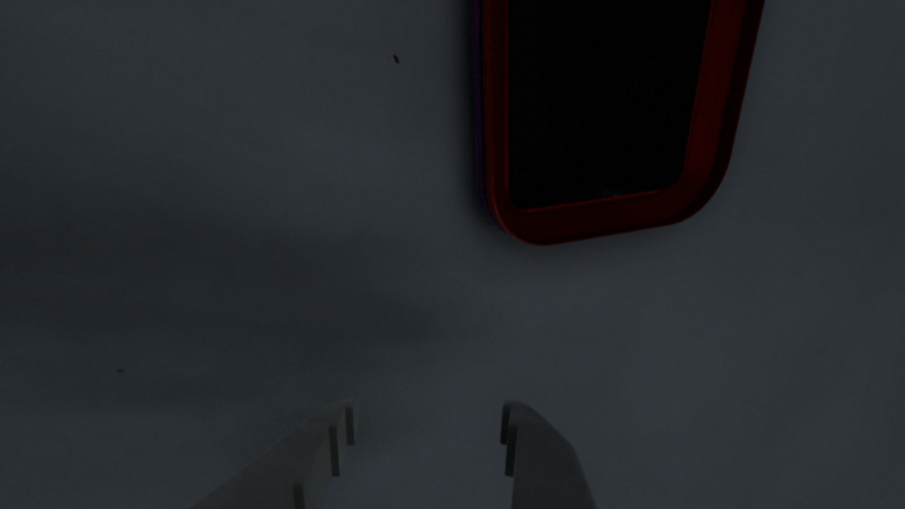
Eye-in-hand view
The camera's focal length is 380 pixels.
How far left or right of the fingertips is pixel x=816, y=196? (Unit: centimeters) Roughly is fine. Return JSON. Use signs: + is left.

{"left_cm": -18}

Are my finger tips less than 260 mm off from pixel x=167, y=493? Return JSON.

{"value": true}

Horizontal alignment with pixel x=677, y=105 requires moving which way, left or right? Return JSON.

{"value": "right"}

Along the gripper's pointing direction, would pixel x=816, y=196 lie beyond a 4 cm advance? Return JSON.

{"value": true}

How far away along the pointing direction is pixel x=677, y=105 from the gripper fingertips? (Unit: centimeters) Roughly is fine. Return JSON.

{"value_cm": 5}

